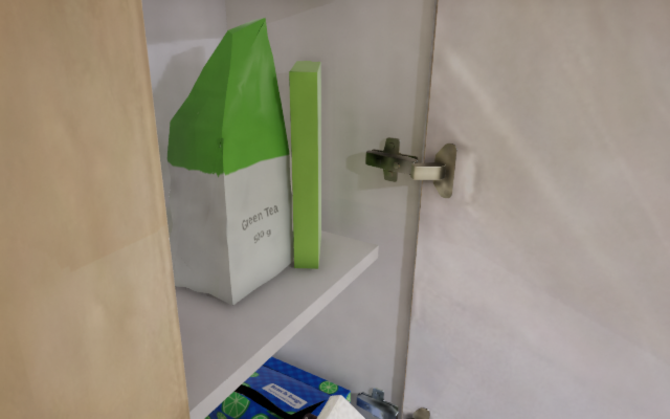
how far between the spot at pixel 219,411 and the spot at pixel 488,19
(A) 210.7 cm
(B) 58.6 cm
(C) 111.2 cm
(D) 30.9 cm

(B) 58.6 cm

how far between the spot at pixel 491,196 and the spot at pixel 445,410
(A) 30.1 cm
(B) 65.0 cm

(A) 30.1 cm

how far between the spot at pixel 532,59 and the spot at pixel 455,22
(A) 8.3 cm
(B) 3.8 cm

(A) 8.3 cm

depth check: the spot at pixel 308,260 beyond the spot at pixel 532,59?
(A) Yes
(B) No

(A) Yes

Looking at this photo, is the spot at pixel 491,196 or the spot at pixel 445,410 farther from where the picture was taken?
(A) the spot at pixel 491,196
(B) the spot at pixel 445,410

(B) the spot at pixel 445,410

